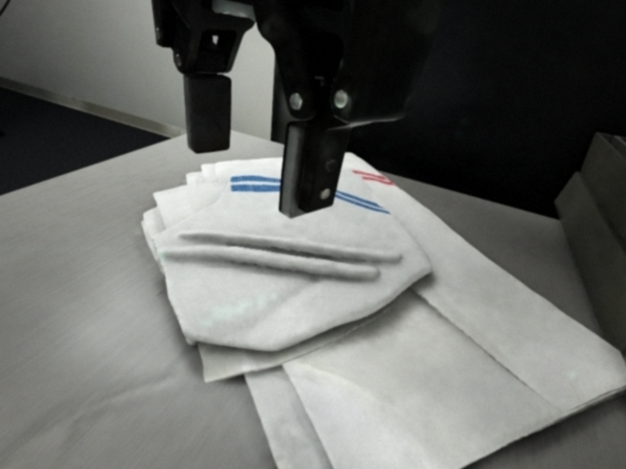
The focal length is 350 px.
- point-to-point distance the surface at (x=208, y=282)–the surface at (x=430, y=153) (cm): 37
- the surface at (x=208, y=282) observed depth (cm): 21
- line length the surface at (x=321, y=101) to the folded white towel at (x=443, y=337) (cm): 17
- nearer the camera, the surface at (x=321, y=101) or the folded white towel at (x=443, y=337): surface at (x=321, y=101)
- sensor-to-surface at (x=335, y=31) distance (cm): 11
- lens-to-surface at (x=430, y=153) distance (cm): 47
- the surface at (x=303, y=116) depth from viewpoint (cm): 11
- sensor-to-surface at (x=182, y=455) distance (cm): 15
